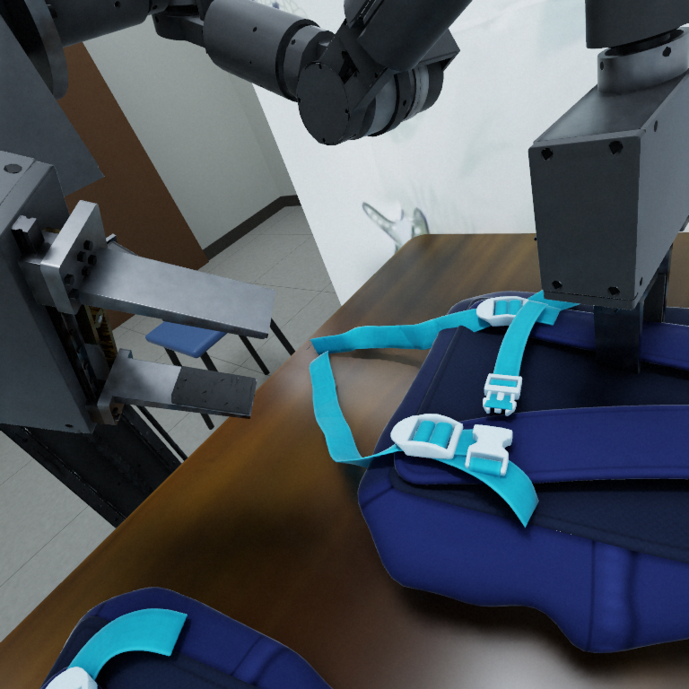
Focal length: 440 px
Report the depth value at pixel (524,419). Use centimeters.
26.4

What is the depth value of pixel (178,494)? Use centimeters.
41.9

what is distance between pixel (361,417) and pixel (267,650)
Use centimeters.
21.1

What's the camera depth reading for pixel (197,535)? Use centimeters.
37.3

